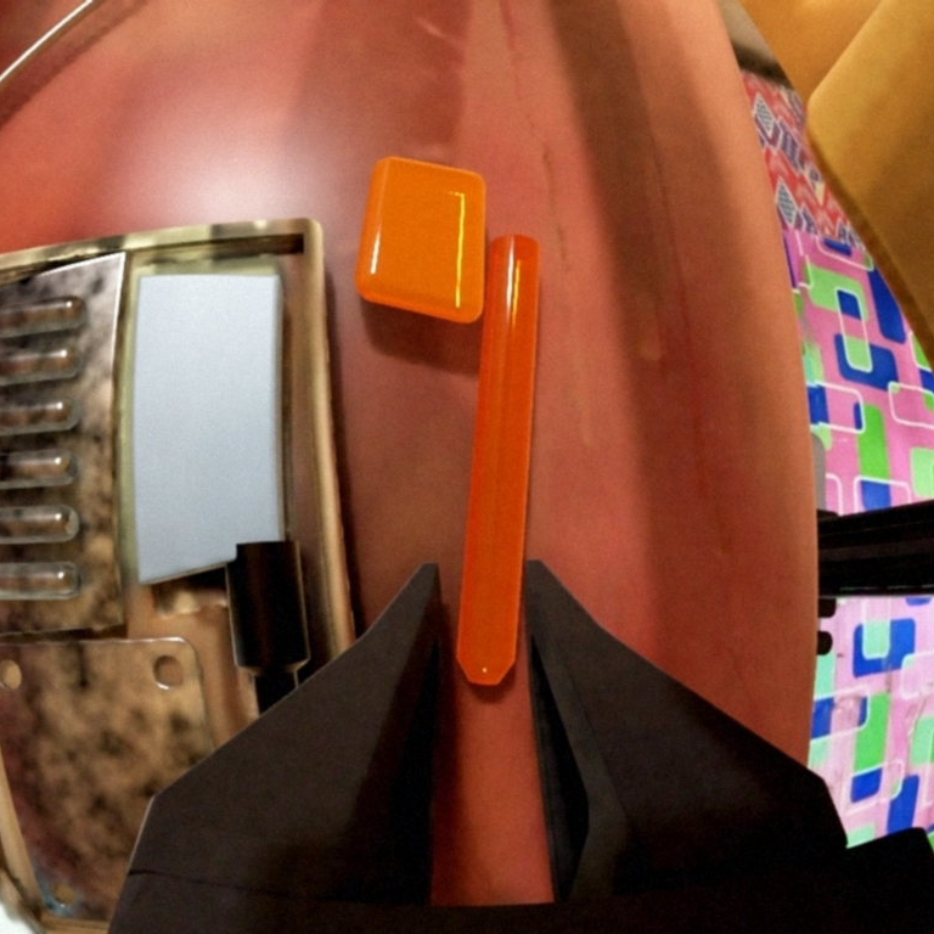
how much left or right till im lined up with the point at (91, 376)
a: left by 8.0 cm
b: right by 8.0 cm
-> a
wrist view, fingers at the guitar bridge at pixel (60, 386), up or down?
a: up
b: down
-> a
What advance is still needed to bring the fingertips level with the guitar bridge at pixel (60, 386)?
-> 1.0 cm
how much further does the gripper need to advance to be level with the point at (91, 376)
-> 1.2 cm
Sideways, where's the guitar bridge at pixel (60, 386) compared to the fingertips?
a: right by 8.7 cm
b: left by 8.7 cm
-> b
